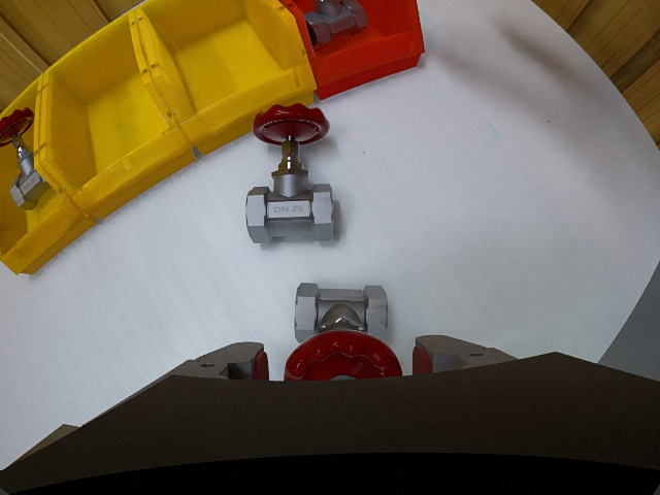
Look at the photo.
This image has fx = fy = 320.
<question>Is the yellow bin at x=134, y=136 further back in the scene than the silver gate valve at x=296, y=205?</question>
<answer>Yes.</answer>
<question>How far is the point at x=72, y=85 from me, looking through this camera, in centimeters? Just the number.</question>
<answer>24.2</answer>
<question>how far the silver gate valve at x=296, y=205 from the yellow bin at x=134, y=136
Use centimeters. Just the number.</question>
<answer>20.0</answer>
